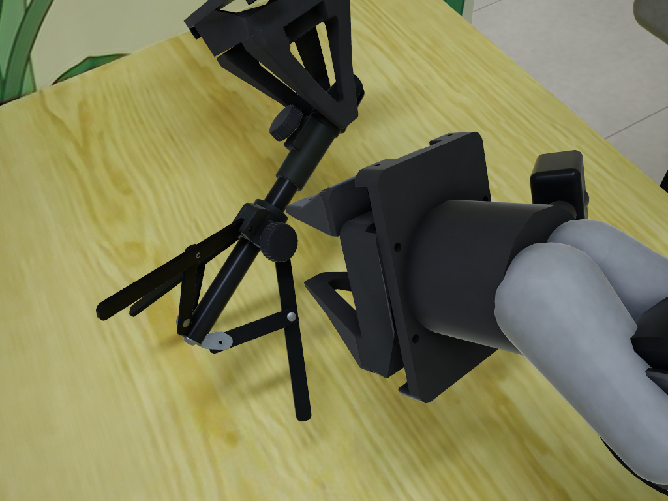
1. depth from camera for the black tabletop tripod at pixel 311,142
Options: 0.263 m | 0.386 m | 0.567 m
0.386 m
2. Compute the depth difference, the surface at 300,76 minus the surface at 636,325.
Options: 0.108 m | 0.231 m | 0.158 m
0.158 m
3. Report the depth value at the surface at 616,380.
Options: 0.059 m | 0.330 m | 0.186 m | 0.105 m
0.186 m
4. If I'm looking through this camera, how far away is the surface at 33,128?
Options: 0.099 m | 0.353 m | 0.187 m | 0.667 m
0.667 m
5. What is the depth separation between the surface at 530,306 and the surface at 318,107, the farther of the two?
Options: 0.078 m | 0.369 m | 0.170 m
0.170 m
6. What is the depth value of the surface at 55,477?
Options: 0.453 m | 0.711 m
0.453 m
